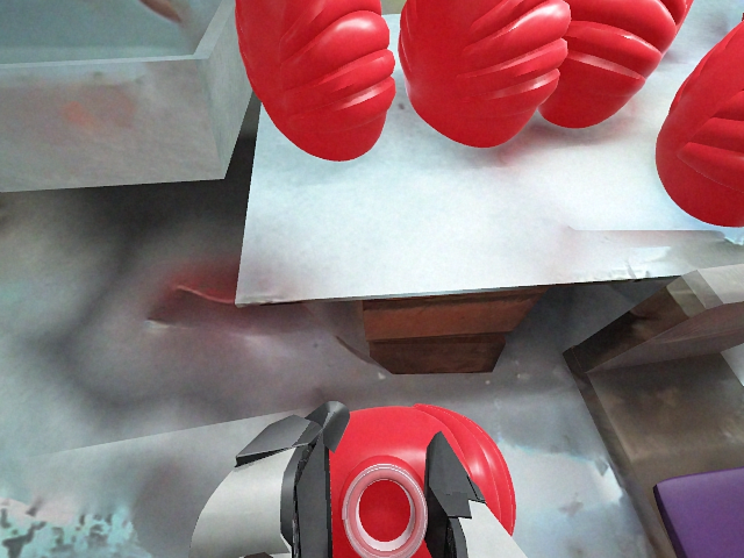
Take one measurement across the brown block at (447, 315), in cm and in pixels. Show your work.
True size ≈ 11.8 cm
Endpoints: (364, 321), (529, 311)
Size in pixels = sqrt((529 - 364)^2 + (321 - 311)^2) = 165 px
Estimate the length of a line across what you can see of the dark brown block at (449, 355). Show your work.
True size ≈ 10.3 cm
Endpoints: (375, 360), (500, 353)
Size in pixels = sqrt((500 - 375)^2 + (360 - 353)^2) = 125 px
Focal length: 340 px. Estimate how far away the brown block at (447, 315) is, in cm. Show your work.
Distance = focal length * true size / size in pixels = 340 * 11.8 / 165 = 24.3 cm
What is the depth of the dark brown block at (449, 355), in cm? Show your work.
Distance = focal length * true size / size in pixels = 340 * 10.3 / 125 = 28.0 cm
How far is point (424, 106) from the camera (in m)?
0.273
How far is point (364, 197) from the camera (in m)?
0.254
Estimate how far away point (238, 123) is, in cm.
46.4
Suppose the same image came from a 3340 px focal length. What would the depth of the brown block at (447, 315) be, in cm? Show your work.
Distance = focal length * true size / size in pixels = 3340 * 11.8 / 165 = 238.9 cm
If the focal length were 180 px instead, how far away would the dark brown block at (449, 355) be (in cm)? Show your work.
Distance = focal length * true size / size in pixels = 180 * 10.3 / 125 = 14.8 cm
